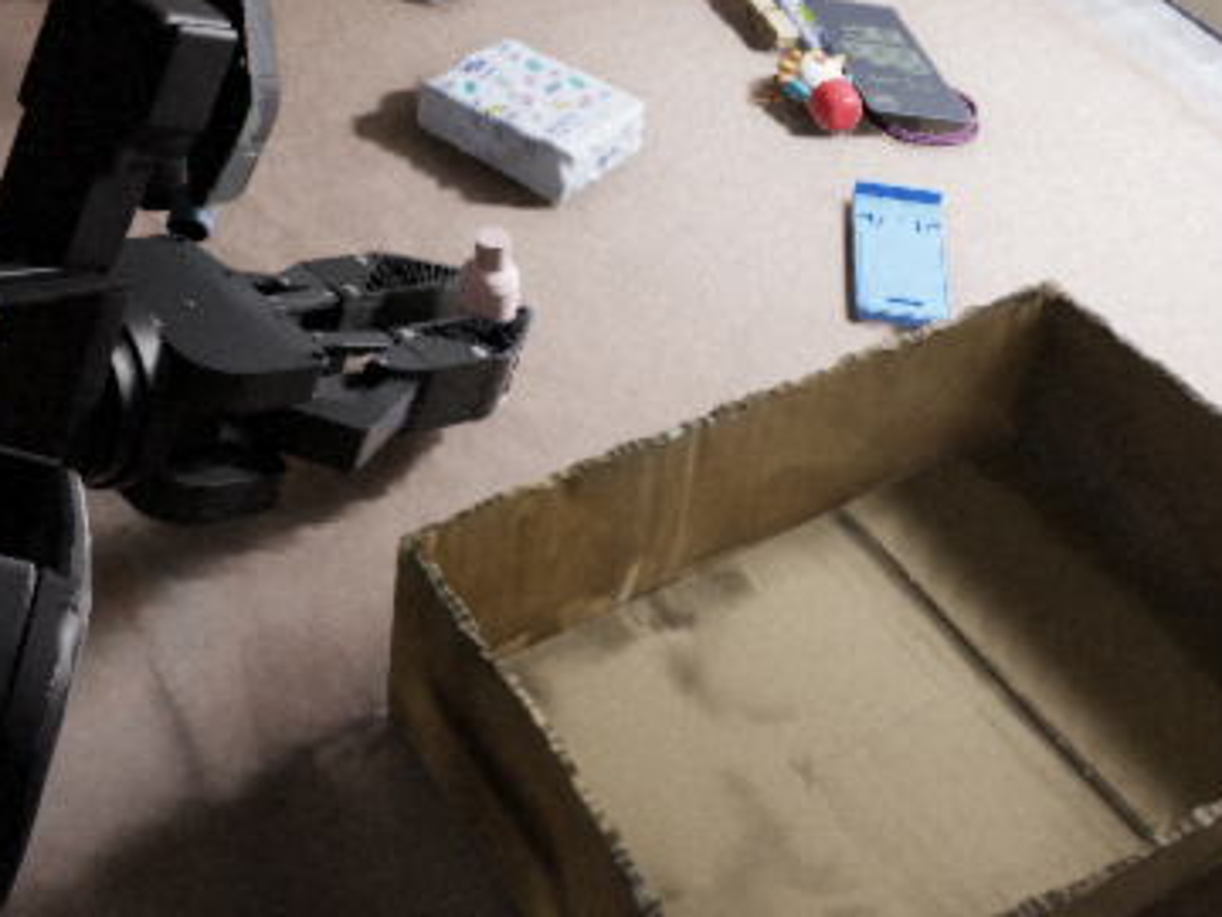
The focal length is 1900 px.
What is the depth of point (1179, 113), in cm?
87.0
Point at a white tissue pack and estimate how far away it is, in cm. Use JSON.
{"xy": [568, 147], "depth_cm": 75.6}
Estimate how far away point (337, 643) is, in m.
0.583
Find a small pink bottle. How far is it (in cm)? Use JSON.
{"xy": [487, 270], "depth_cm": 63.4}
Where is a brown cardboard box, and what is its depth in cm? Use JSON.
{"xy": [765, 657], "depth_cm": 58.9}
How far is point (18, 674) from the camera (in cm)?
38.2
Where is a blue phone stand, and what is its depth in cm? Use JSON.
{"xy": [918, 263], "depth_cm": 75.3}
